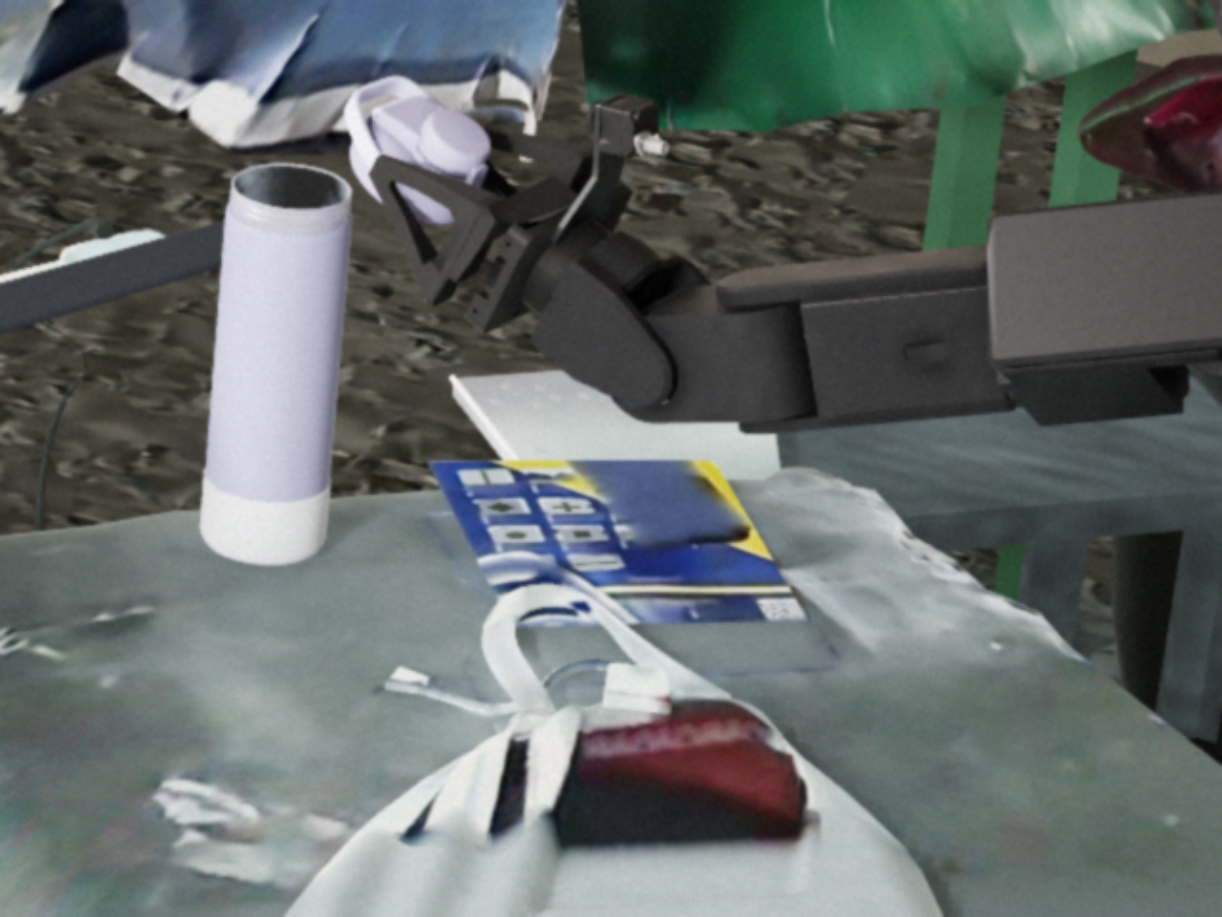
What's the depth of the lavender water bottle near <258, 499> in this frame? No need to be exact. Roughly 10 feet.
